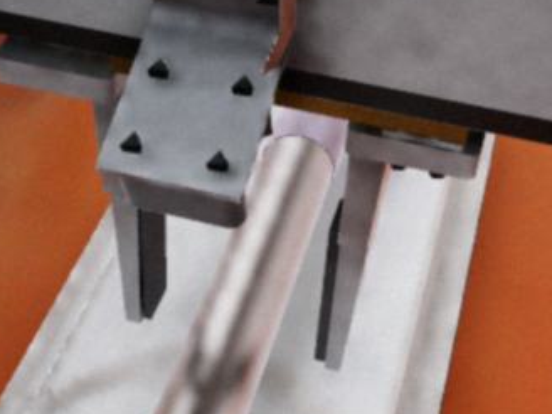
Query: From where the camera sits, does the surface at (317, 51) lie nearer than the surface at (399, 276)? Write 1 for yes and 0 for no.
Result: 1
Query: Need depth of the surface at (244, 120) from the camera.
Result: About 211mm from the camera.
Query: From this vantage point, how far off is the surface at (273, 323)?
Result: Depth: 310mm.
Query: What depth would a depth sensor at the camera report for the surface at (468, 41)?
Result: It's about 212mm away.
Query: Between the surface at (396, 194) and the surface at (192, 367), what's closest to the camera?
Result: The surface at (192, 367) is nearer the lens.
